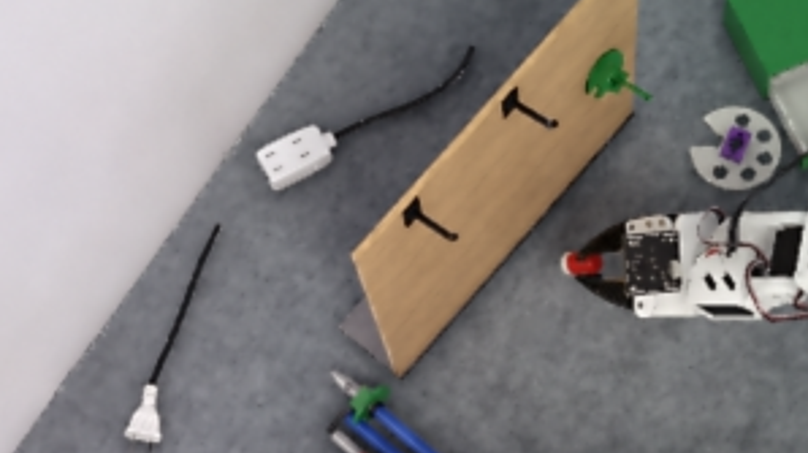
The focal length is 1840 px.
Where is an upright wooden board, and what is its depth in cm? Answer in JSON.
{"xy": [405, 256], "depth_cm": 112.8}
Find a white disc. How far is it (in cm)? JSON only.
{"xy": [725, 117], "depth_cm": 133.9}
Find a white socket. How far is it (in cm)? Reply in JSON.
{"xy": [280, 172], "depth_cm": 134.6}
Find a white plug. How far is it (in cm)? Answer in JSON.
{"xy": [147, 416], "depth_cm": 129.9}
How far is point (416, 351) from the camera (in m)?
1.28
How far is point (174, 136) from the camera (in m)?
1.28
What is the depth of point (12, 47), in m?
1.03
